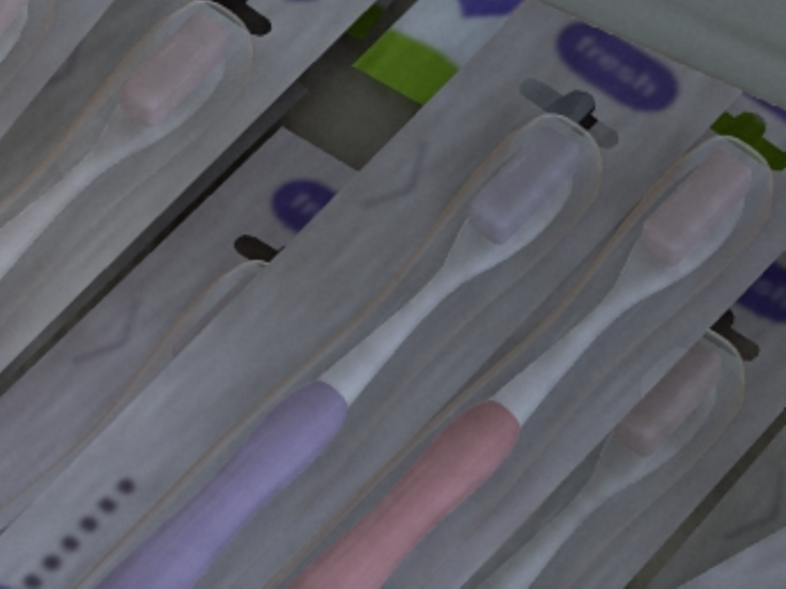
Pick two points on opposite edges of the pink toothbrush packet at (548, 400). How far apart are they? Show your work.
Real size: about 2.7 cm
Opposite edges: (496, 350), (594, 445)
Apparent size = sqrt((594 - 496)^2 + (445 - 350)^2) = 136 px
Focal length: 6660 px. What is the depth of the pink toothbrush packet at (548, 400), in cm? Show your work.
Distance = focal length * real size / apparent size = 6660 * 2.7 / 136 = 132.2 cm
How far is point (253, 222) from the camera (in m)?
1.31
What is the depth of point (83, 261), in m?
1.29
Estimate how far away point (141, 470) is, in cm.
125.6
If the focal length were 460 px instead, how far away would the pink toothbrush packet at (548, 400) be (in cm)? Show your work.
Distance = focal length * real size / apparent size = 460 * 2.7 / 136 = 9.1 cm
